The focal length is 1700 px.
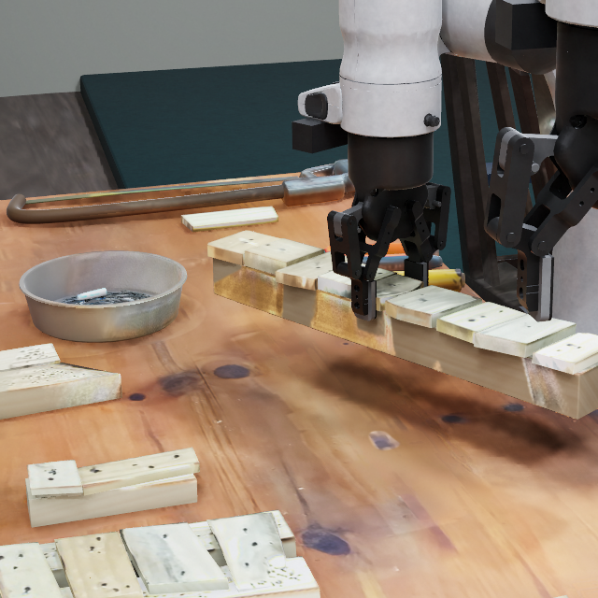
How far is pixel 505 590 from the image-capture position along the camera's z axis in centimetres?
127.7

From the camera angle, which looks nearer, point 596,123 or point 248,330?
point 596,123

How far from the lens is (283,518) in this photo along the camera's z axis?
4.391ft

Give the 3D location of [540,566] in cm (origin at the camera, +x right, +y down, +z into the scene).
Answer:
(18.6, 20.7, 130.9)

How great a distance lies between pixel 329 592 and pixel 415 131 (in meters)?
0.407

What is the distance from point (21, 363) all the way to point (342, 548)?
1.474 feet

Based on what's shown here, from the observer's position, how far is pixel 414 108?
1437 mm

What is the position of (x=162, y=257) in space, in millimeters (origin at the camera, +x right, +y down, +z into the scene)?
(-152, -46, 1878)

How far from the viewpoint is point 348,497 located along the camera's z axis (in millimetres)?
1425

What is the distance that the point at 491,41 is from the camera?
1432 millimetres

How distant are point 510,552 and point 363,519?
0.128 metres

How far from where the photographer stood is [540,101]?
270.5 centimetres

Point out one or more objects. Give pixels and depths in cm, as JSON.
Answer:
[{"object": "pointed plank", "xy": [89, 383], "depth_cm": 161.0}, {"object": "pale offcut", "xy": [204, 220], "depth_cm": 212.3}, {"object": "hacksaw", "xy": [299, 189], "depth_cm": 219.2}]

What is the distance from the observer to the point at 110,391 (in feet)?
5.319

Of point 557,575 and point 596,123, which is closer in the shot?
point 596,123

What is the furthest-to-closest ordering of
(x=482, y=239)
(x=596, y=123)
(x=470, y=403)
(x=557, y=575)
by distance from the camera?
(x=482, y=239), (x=470, y=403), (x=557, y=575), (x=596, y=123)

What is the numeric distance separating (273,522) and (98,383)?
0.353 metres

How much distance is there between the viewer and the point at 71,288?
6.206 ft
